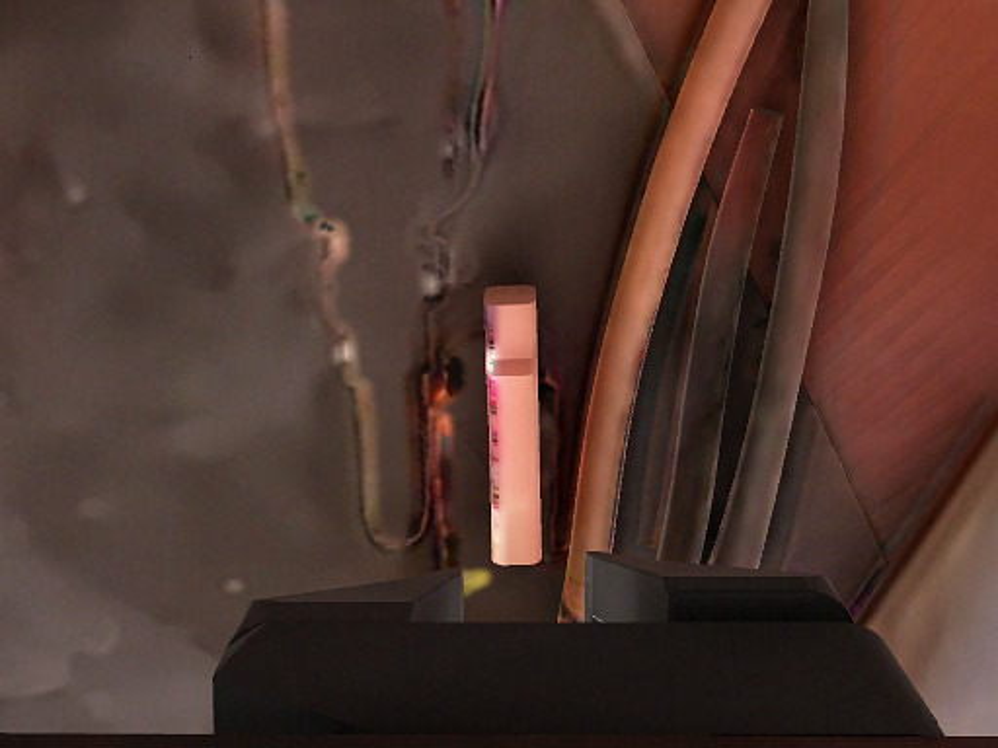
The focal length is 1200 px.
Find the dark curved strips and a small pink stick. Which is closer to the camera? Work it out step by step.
Dark curved strips: pixel (825, 18), depth ≈ 21.3 cm
Small pink stick: pixel (519, 476), depth ≈ 24.6 cm
Comparison: 21.3 < 24.6
Closer to the camera: dark curved strips
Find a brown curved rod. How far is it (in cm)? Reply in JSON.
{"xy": [597, 493], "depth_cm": 25.7}
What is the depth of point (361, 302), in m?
0.247
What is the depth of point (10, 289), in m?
0.245
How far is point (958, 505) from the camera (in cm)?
25.4
